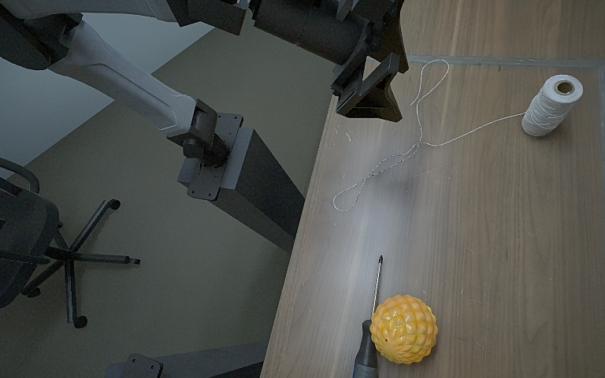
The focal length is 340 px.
<question>How far is the yellow ball @ 408,338 from me, looking through this camera? Answer in cm. Answer in JSON.</question>
<answer>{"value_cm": 42.8}</answer>
<question>When you look at this photo, can you tell me which of the two, the white spool @ 558,99 or the spot at pixel 315,2, is positioned farther away from the camera that took it? Answer in JSON.</question>
<answer>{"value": "white spool @ 558,99"}</answer>
<question>I'm wondering how far the white spool @ 558,99 is from the yellow ball @ 408,338. Answer in cm. Answer in JSON.</question>
<answer>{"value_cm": 39.2}</answer>
<question>What's the distance to the spot at pixel 284,127 from the camera position? Answer in cm. Answer in JSON.</question>
<answer>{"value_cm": 175.2}</answer>
<question>Distance of the spot at pixel 161,178 from the lens? Answer in cm. Answer in JSON.</question>
<answer>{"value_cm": 183.1}</answer>
<question>camera to the spot at pixel 362,90 distance pls
Answer in cm. Answer in JSON.</question>
<answer>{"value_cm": 35.8}</answer>
<question>How far back from the lens is the spot at pixel 437,185? Answer in cm. Answer in JSON.</question>
<answer>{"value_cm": 57.6}</answer>
<question>What's the z-distance of the spot at pixel 524,72 from the camera? Answer in cm. Answer in JSON.</question>
<answer>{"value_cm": 60.9}</answer>
